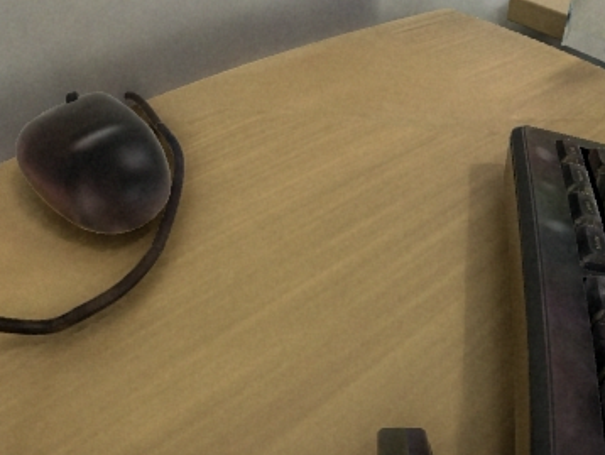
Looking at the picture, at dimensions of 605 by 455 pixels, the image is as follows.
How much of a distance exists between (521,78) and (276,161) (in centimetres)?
17.8

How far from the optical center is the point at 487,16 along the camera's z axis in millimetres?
482

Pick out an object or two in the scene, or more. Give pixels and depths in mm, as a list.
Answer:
- black computer mouse (119, 185): 192 mm

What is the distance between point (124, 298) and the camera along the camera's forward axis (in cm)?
18.5

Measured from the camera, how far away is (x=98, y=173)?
19.3 centimetres

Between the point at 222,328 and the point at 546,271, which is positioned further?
the point at 222,328

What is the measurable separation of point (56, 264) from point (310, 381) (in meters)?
0.12

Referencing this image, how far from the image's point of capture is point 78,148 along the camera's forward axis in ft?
0.66

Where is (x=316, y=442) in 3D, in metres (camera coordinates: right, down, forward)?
(0.003, 0.060, 0.140)

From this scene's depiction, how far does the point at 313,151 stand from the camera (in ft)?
0.82

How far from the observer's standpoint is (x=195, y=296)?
0.18 meters

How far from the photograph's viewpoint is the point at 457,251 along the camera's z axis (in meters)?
0.20

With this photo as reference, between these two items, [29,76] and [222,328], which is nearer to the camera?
[222,328]

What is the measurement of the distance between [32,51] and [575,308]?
28.1 centimetres

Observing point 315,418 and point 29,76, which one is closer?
point 315,418

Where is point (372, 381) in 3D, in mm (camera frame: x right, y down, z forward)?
(20, 47, 154)

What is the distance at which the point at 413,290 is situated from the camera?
0.595 ft

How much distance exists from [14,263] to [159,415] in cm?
10.3
